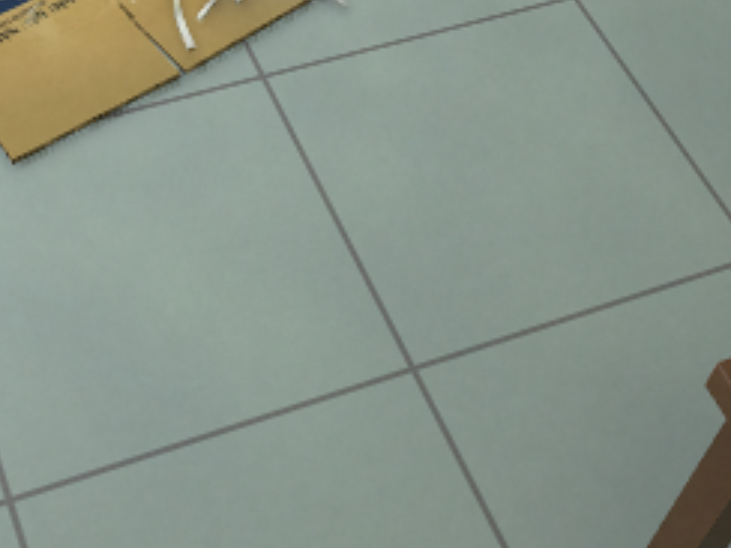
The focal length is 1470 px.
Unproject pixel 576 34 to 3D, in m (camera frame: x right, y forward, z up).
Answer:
(0.307, 2.142, 0.351)

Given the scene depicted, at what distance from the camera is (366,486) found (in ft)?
5.57

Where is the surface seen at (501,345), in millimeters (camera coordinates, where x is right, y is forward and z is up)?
(166, 1825, -87)

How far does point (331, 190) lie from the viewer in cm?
193.2

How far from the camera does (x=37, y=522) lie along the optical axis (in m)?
1.63

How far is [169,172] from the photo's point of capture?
6.300ft

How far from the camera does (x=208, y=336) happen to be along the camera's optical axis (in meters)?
1.78

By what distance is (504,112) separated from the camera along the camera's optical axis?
2.04 m

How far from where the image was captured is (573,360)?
71.81 inches

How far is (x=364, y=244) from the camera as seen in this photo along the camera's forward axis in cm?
188.9

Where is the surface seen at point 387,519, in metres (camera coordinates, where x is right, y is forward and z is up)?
(0.024, 1.678, -0.276)

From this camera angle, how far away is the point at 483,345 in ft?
5.98
